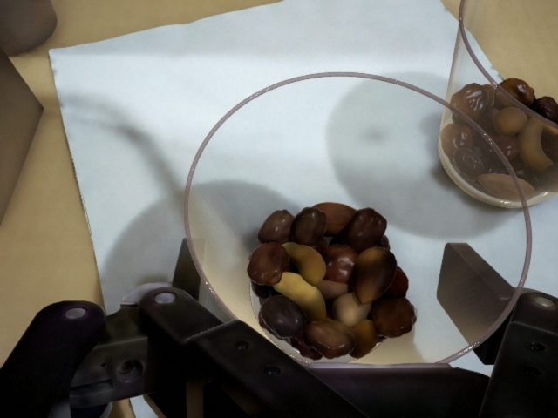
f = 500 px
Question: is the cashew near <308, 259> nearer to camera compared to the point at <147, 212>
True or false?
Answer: True.

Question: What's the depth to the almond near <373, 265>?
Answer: 6.7 in.

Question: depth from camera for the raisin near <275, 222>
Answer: 7.0 in.

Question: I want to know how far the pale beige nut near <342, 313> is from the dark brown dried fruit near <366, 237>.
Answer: 1.1 in.

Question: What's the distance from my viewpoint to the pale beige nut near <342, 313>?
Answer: 6.6 in.

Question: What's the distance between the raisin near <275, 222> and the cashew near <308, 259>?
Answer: 0.7 in.

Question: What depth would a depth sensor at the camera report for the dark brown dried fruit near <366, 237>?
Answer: 7.0 in.

